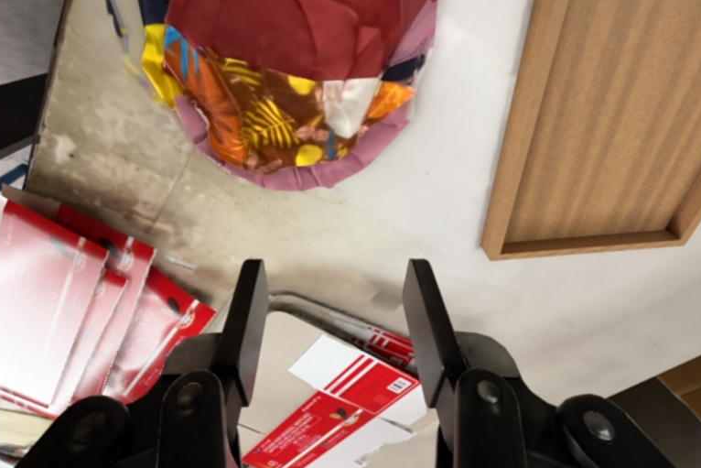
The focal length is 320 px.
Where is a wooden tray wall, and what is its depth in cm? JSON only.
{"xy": [542, 48], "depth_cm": 21.6}
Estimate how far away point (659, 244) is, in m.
0.31
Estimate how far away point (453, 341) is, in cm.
7.9
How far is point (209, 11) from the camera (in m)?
0.21
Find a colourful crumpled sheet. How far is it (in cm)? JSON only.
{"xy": [308, 33], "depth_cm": 21.7}
